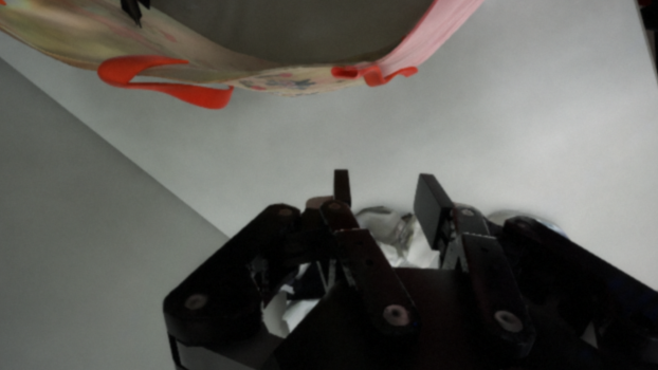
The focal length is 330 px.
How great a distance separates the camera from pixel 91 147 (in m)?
0.55

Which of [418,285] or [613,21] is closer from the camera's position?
[418,285]

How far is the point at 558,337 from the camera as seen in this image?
80mm

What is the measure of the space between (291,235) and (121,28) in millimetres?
313

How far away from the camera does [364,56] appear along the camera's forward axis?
40.6cm

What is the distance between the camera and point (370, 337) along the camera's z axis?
74 mm

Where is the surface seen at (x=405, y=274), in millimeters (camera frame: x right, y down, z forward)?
(23, 27, 98)

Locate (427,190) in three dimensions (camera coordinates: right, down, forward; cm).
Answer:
(4.6, 0.3, 15.4)

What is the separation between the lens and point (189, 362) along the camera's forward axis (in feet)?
0.27

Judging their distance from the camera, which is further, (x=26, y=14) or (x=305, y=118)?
(x=305, y=118)

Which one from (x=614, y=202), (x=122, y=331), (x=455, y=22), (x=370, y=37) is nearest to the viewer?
(x=455, y=22)

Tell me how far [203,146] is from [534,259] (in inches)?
21.71

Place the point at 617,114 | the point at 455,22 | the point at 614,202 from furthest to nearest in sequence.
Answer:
the point at 614,202 → the point at 617,114 → the point at 455,22

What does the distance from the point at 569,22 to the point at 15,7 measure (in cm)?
62.1

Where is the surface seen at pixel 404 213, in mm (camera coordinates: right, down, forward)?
(148, 55, 645)

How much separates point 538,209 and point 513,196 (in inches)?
2.53

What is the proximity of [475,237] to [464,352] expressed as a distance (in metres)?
0.04

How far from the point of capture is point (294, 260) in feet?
0.41

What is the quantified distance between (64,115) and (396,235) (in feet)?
2.01

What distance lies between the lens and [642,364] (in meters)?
0.08

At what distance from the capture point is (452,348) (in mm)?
75

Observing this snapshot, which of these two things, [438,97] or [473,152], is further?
[473,152]

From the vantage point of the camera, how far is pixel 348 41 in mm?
284
